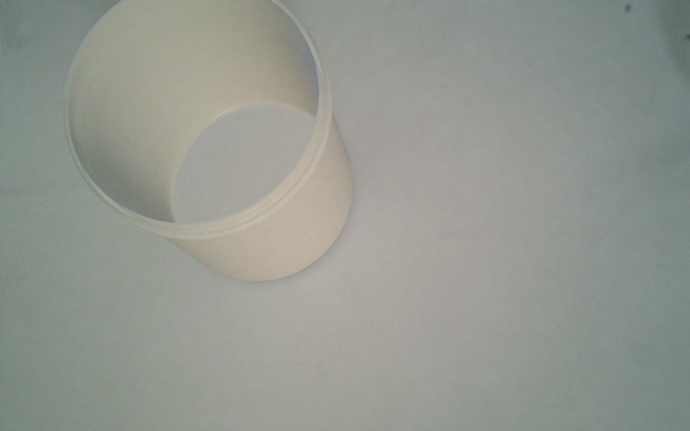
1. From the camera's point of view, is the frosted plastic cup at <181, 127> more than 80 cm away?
no
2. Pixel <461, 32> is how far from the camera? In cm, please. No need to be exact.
58 cm
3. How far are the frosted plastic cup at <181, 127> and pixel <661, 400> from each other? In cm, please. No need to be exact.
26 cm
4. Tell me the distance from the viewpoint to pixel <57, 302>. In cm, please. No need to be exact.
57 cm
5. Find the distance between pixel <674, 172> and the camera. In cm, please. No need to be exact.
55 cm
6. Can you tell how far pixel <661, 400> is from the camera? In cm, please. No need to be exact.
53 cm
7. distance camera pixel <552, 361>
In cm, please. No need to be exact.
54 cm
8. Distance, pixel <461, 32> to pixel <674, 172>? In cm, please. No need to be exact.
12 cm
